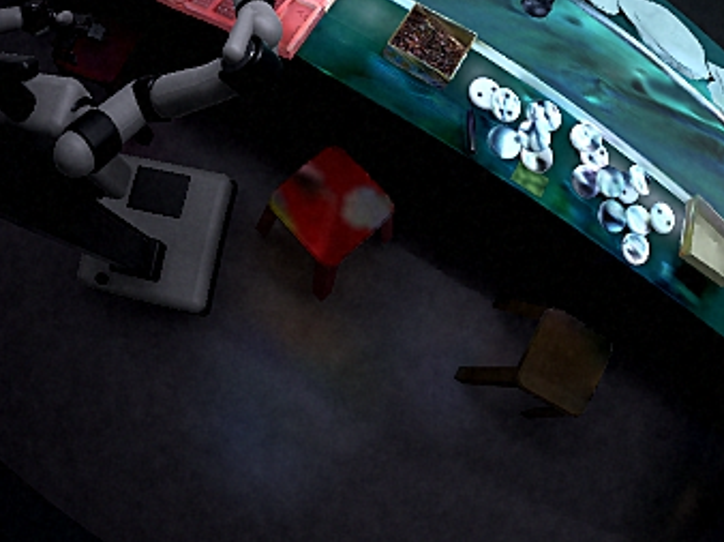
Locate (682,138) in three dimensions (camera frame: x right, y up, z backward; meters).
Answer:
(0.957, 0.385, -1.208)

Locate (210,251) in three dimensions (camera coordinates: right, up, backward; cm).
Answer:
(-49.3, 5.7, -155.0)

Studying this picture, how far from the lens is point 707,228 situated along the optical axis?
116.7cm

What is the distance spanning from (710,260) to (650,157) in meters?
0.351

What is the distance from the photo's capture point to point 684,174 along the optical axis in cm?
119.1

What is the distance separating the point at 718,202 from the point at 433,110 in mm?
937

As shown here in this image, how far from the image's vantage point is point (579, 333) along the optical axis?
4.680ft

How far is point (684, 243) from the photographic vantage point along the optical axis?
113.1 centimetres

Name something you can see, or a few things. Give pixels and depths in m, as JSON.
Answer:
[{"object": "red stool", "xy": [345, 198], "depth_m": 1.385}]

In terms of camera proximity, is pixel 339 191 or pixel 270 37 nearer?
pixel 270 37

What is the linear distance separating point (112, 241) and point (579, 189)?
3.829 feet

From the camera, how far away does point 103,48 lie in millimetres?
1342

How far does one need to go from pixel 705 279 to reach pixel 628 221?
0.336 m

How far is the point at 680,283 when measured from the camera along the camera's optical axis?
3.720ft

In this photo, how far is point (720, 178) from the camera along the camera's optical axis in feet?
3.980

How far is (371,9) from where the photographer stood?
43.85 inches

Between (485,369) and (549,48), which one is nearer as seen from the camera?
(549,48)

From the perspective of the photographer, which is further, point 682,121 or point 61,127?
point 682,121
